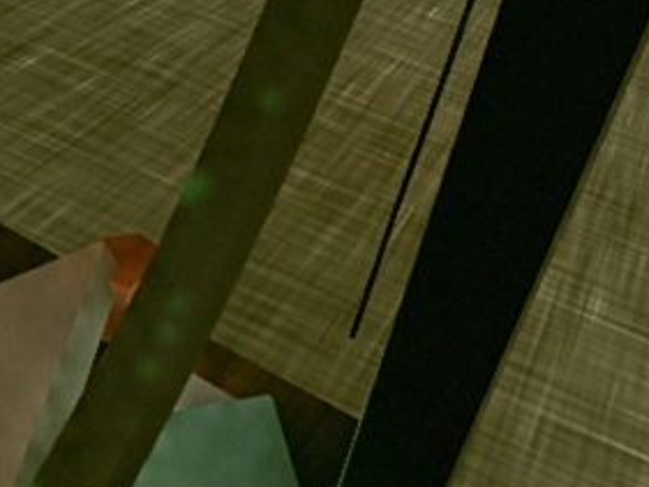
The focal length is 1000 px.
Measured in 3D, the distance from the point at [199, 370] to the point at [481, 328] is 0.112 metres.
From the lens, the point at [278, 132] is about 0.054 metres away.
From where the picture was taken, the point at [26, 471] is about 0.198 metres away.
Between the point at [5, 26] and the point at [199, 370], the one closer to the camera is the point at [199, 370].
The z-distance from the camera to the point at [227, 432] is 0.236 metres.
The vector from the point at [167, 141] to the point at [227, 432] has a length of 0.802 metres.
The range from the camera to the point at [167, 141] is 1.014 metres.
